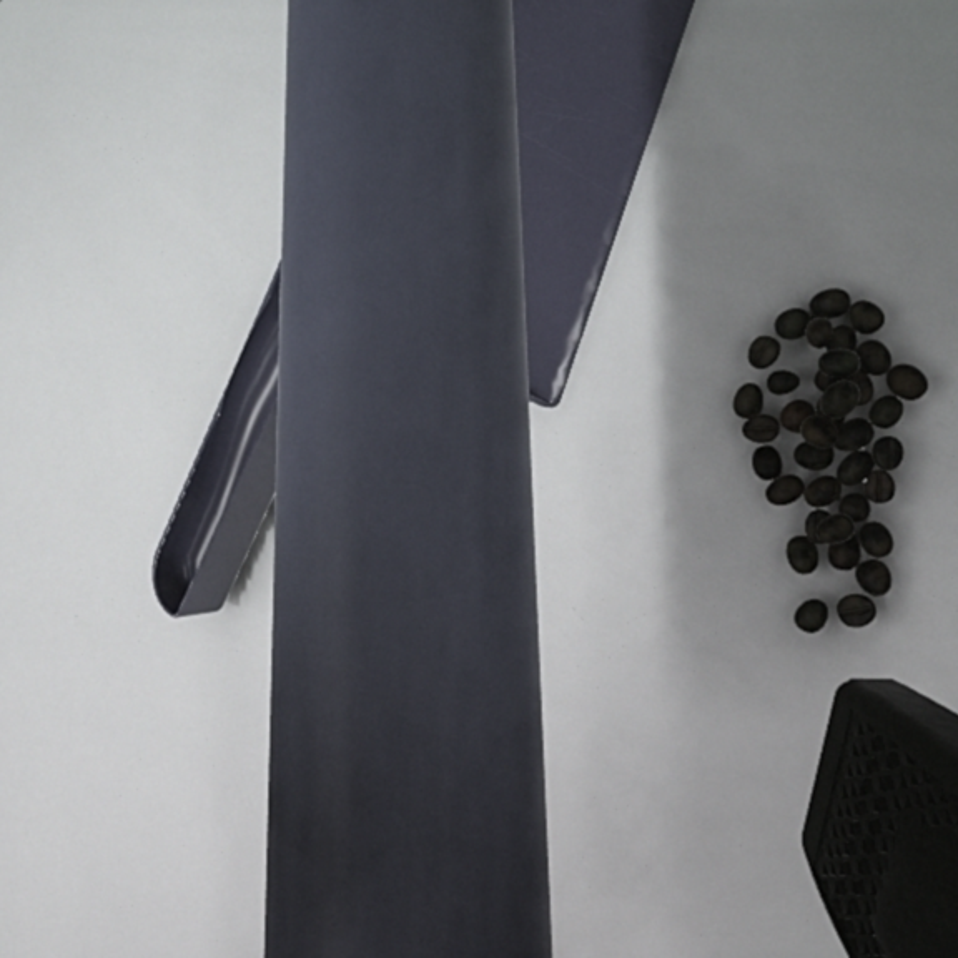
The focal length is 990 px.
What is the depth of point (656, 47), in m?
0.294
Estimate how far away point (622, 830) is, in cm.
29.6
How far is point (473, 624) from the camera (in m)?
0.088
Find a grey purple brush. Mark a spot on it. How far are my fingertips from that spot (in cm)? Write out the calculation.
Where the fingertips would meet: pixel (348, 753), depth: about 10.0 cm
Grey purple brush: pixel (401, 110), depth: about 9.9 cm
Ahead = object depth - fingertip depth = 9.9 - 10.0 = -0.1 cm
Right of the fingertips: about 0.5 cm
Down from the fingertips: about -6.5 cm
Straight-line distance = sqrt(ahead^2 + right^2 + down^2) = sqrt((-0.1)^2 + 0.5^2 + (-6.5)^2) = 6.5 cm
